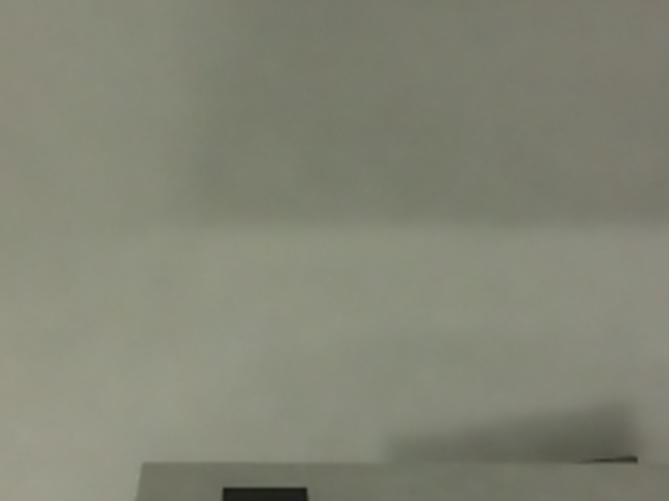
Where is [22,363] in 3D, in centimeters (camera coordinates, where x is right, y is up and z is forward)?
(-4.7, -1.7, 16.5)

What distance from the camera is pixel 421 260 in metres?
0.165

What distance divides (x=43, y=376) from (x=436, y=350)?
0.197 feet

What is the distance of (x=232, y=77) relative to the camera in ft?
0.503

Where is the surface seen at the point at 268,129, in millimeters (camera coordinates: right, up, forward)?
(-9, 17, 156)

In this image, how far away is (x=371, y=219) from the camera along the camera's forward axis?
0.162m

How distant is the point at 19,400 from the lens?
16.7cm

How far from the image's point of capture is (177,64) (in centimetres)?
15.2

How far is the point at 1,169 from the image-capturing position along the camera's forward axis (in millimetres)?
155

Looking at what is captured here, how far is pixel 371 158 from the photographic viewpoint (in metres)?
0.159

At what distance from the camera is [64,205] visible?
157mm

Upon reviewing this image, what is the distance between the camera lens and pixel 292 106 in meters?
0.155

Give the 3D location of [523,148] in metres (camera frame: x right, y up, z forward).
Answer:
(0.026, 0.014, 0.160)
